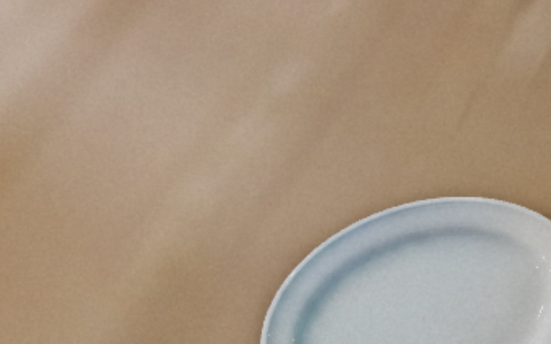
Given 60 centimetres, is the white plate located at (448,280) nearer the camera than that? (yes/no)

Yes

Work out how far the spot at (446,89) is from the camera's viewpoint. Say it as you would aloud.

Forty-one centimetres

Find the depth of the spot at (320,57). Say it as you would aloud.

Forty-five centimetres

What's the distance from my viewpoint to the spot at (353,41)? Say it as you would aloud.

Forty-six centimetres

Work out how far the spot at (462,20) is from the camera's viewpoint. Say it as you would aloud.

Forty-five centimetres

